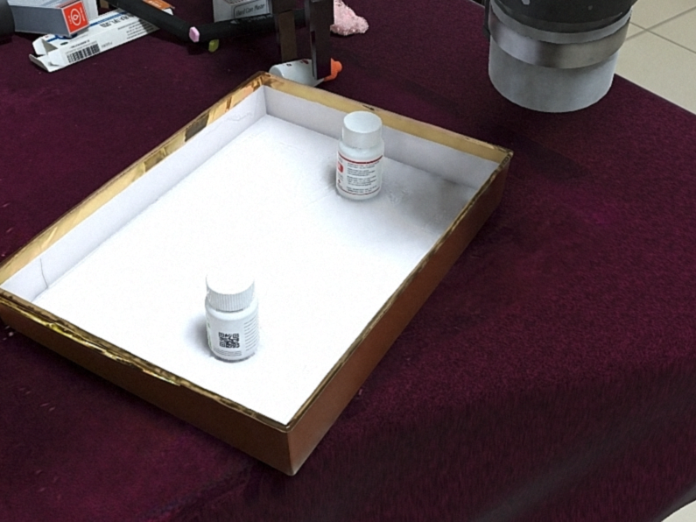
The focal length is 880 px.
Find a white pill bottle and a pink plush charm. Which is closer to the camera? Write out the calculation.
White pill bottle: pixel (230, 343), depth: about 54.8 cm
Pink plush charm: pixel (347, 19), depth: about 89.2 cm
Comparison: 54.8 < 89.2
Answer: white pill bottle
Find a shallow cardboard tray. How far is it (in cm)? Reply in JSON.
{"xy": [262, 200], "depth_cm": 68.8}
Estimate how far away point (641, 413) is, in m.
0.628
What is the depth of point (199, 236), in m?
0.652
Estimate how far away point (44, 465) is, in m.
0.496
